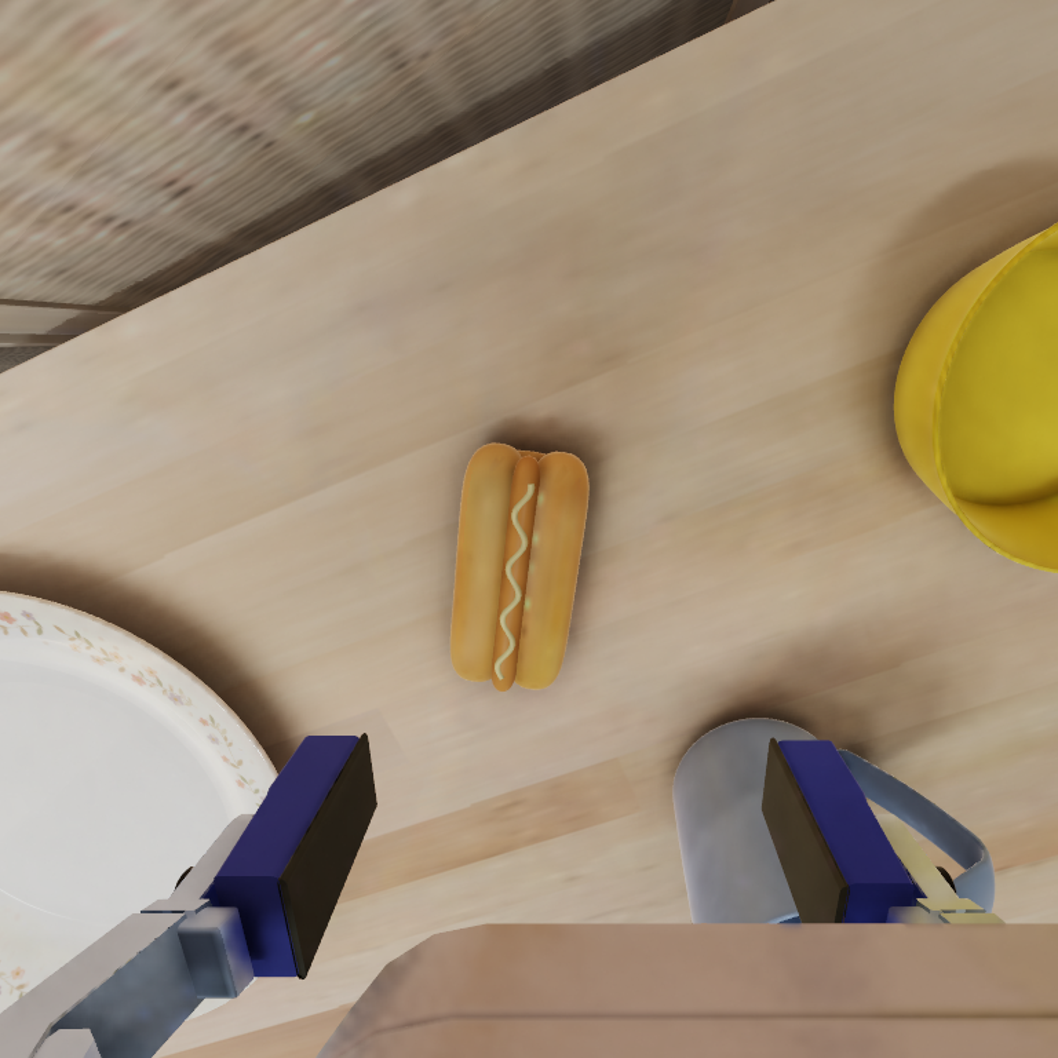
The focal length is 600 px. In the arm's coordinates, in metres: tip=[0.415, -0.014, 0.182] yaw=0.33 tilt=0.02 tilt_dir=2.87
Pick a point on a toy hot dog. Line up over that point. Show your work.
Toy hot dog: pixel (518, 624)
Spot straight below the gripper: (582, 543)
Offset right in the image ≈ -0.026 m
Offset up in the image ≈ -0.025 m
Image right, in the arm's axes = (cos(yaw), sin(yaw)) = (cos(0.33), sin(0.33)) = (0.946, 0.324)
Image up, in the arm's axes = (-sin(yaw), cos(yaw)) = (-0.324, 0.946)
Move = offset right × image right + offset up × image up = -0.026 × (0.946, 0.324) + (-0.025) × (-0.324, 0.946) = (-0.016, -0.032) m
Goal = tip + move = (0.415, -0.014) + (-0.016, -0.032) = (0.399, -0.046) m
Distance to move = √((-0.016)² + (-0.032)²) = 0.036 m
Lined up to begin with (within 0.02 m)? 0.036 ≥ 0.02, so no
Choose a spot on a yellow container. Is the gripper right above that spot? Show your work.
Yellow container: pixel (1009, 382)
Spot straight below the gripper: (582, 543)
Offset right in the image ≈ 0.163 m
Offset up in the image ≈ 0.069 m
Image right, in the arm's axes = (cos(yaw), sin(yaw)) = (cos(0.33), sin(0.33)) = (0.946, 0.324)
Image up, in the arm's axes = (-sin(yaw), cos(yaw)) = (-0.324, 0.946)
Move = offset right × image right + offset up × image up = 0.163 × (0.946, 0.324) + 0.069 × (-0.324, 0.946) = (0.132, 0.118) m
Goal = tip + move = (0.415, -0.014) + (0.132, 0.118) = (0.547, 0.104) m
Distance to move = √(0.132² + 0.118²) = 0.177 m
Lined up (within 0.02 m)? 0.177 ≥ 0.02, so no
